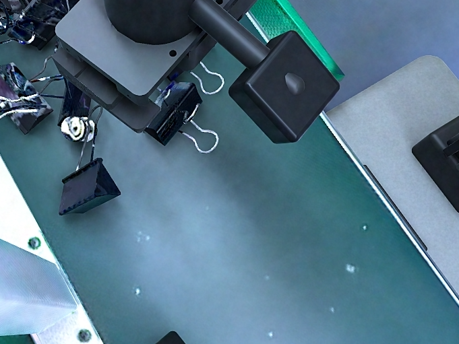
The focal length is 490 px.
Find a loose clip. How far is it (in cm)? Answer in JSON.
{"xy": [11, 85], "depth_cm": 39.6}
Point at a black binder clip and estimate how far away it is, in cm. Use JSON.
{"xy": [178, 102], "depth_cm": 40.1}
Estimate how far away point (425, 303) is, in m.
0.38
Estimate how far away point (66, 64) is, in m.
0.28
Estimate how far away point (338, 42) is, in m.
1.24
